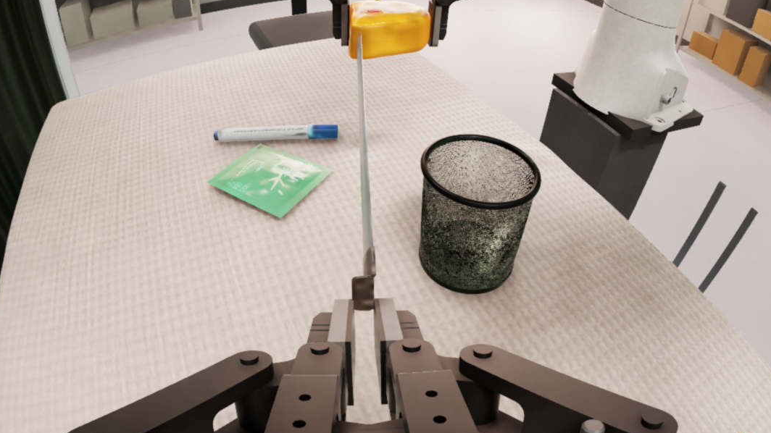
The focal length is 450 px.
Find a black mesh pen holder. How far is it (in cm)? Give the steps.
Location: (432, 267)
Opposite edges: (478, 293), (481, 134)
Span in the image = √((481 - 478)² + (293 - 134)²) = 159 px
Real span ≈ 12.1 cm
Depth = focal length · real span / span in the image = 450 · 12.1 / 159 = 34.2 cm
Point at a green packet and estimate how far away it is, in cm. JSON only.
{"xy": [280, 180], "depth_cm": 42.1}
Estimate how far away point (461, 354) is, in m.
0.110
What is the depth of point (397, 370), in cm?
10.3
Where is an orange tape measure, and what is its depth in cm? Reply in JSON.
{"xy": [393, 27], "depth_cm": 32.2}
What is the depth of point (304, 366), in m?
0.104
